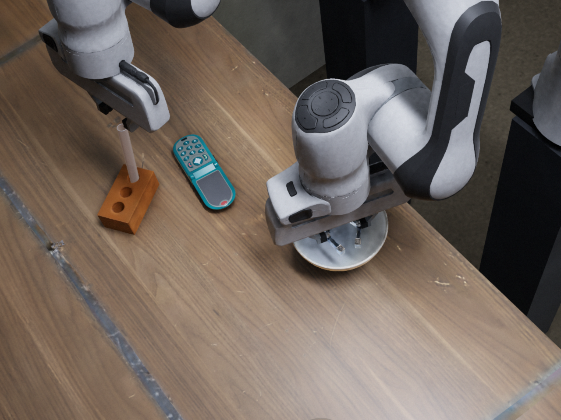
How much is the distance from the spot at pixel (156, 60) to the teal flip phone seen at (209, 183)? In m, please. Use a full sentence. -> Going straight from the spot at pixel (156, 60) to the teal flip phone seen at (209, 183) covers 0.3 m.
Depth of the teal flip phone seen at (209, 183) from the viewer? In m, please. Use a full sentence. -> The camera is separated from the teal flip phone seen at (209, 183) by 1.3 m.
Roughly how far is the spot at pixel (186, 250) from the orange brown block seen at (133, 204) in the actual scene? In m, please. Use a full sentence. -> The real-world distance between the spot at pixel (186, 250) and the orange brown block seen at (133, 204) is approximately 0.1 m.
